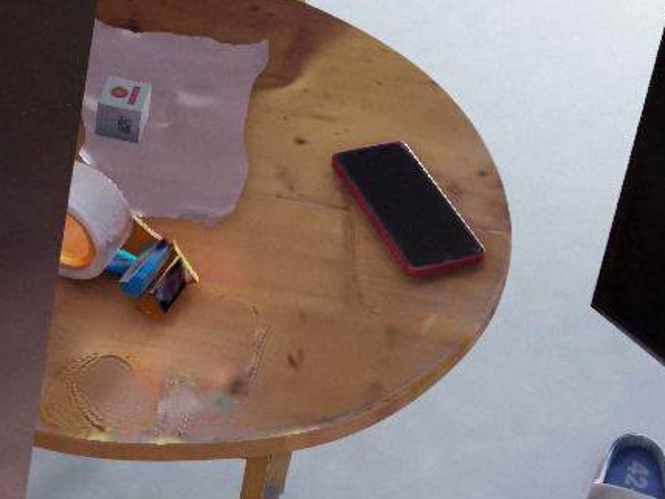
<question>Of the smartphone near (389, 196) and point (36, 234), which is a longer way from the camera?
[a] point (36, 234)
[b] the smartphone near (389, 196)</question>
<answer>b</answer>
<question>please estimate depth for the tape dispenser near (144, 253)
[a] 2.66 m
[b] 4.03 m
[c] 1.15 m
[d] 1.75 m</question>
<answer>d</answer>
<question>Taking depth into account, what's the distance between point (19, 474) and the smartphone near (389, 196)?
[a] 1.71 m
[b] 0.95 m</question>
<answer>b</answer>
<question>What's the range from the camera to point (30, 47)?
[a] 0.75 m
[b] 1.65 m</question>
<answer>a</answer>
